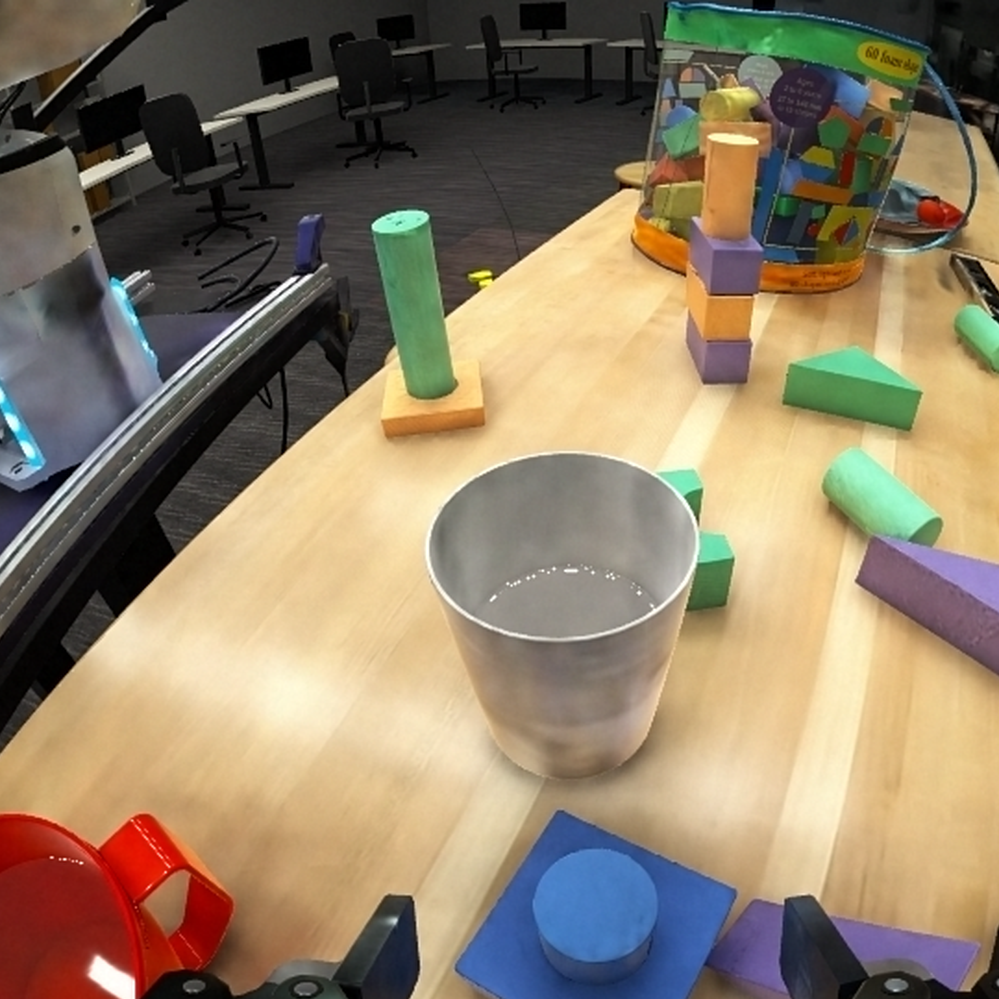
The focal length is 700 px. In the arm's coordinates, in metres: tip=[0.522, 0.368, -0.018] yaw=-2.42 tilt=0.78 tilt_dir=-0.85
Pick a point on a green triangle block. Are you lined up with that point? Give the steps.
Green triangle block: at (846, 393)
Spot straight below the gripper: (599, 960)
Error right in the image ≈ 0.190 m
Error up in the image ≈ 0.393 m
Image right, in the arm's axes = (cos(yaw), sin(yaw)) = (cos(-2.42), sin(-2.42)) = (-0.751, -0.661)
Image up, in the arm's axes = (-sin(yaw), cos(yaw)) = (0.661, -0.751)
Move = error right · image right + error up · image up = 0.190 · (-0.751, -0.661) + 0.393 · (0.661, -0.751) = (0.117, -0.421) m
New position = tip + move = (0.522, 0.368) + (0.117, -0.421) = (0.639, -0.053) m
Length of the move = √(0.117² + (-0.421)²) = 0.437 m
Lined up (within 0.02 m)? 0.437 ≥ 0.02, so no
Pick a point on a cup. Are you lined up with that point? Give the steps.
Cup: at (578, 687)
Spot straight below the gripper: (599, 960)
Error right in the image ≈ -0.006 m
Error up in the image ≈ 0.090 m
Image right, in the arm's axes = (cos(yaw), sin(yaw)) = (cos(-2.42), sin(-2.42)) = (-0.751, -0.661)
Image up, in the arm's axes = (-sin(yaw), cos(yaw)) = (0.661, -0.751)
Move = error right · image right + error up · image up = -0.006 · (-0.751, -0.661) + 0.090 · (0.661, -0.751) = (0.064, -0.064) m
New position = tip + move = (0.522, 0.368) + (0.064, -0.064) = (0.586, 0.304) m
Length of the move = √(0.064² + (-0.064)²) = 0.091 m
Lined up (within 0.02 m)? 0.091 ≥ 0.02, so no
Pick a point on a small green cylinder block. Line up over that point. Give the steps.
Small green cylinder block: at (909, 518)
Spot straight below the gripper: (599, 960)
Error right in the image ≈ 0.181 m
Error up in the image ≈ 0.235 m
Image right, in the arm's axes = (cos(yaw), sin(yaw)) = (cos(-2.42), sin(-2.42)) = (-0.751, -0.661)
Image up, in the arm's axes = (-sin(yaw), cos(yaw)) = (0.661, -0.751)
Move = error right · image right + error up · image up = 0.181 · (-0.751, -0.661) + 0.235 · (0.661, -0.751) = (0.019, -0.296) m
New position = tip + move = (0.522, 0.368) + (0.019, -0.296) = (0.541, 0.072) m
Length of the move = √(0.019² + (-0.296)²) = 0.297 m
Lined up already (within 0.02 m)? 0.297 ≥ 0.02, so no
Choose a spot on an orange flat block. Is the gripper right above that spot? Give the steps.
Orange flat block: at (396, 419)
Spot straight below the gripper: (599, 960)
Error right in the image ≈ -0.142 m
Error up in the image ≈ 0.364 m
Image right, in the arm's axes = (cos(yaw), sin(yaw)) = (cos(-2.42), sin(-2.42)) = (-0.751, -0.661)
Image up, in the arm's axes = (-sin(yaw), cos(yaw)) = (0.661, -0.751)
Move = error right · image right + error up · image up = -0.142 · (-0.751, -0.661) + 0.364 · (0.661, -0.751) = (0.347, -0.180) m
New position = tip + move = (0.522, 0.368) + (0.347, -0.180) = (0.869, 0.188) m
Length of the move = √(0.347² + (-0.180)²) = 0.391 m
Lined up (within 0.02 m)? 0.391 ≥ 0.02, so no
